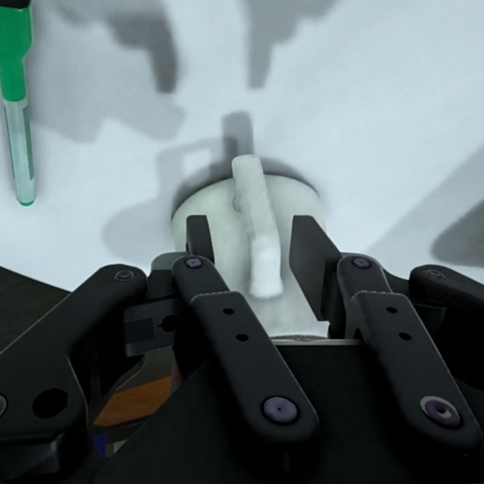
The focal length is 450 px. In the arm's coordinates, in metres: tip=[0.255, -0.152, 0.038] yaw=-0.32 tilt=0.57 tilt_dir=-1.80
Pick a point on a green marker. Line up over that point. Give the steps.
Green marker: pixel (19, 157)
Where the gripper would land: (224, 114)
Offset right in the picture ≈ -0.097 m
Offset up in the picture ≈ -0.015 m
Picture right, in the arm's axes = (cos(yaw), sin(yaw)) = (cos(-0.32), sin(-0.32)) = (0.949, -0.315)
Picture up, in the arm's axes = (-sin(yaw), cos(yaw)) = (0.315, 0.949)
Move = offset right × picture right + offset up × picture up = -0.097 × (0.949, -0.315) + (-0.015) × (0.315, 0.949) = (-0.097, 0.016) m
New position = tip + move = (0.255, -0.152) + (-0.097, 0.016) = (0.158, -0.136) m
Distance to move = √((-0.097)² + 0.016²) = 0.098 m
Lined up before moving (within 0.02 m)? 0.098 ≥ 0.02, so no
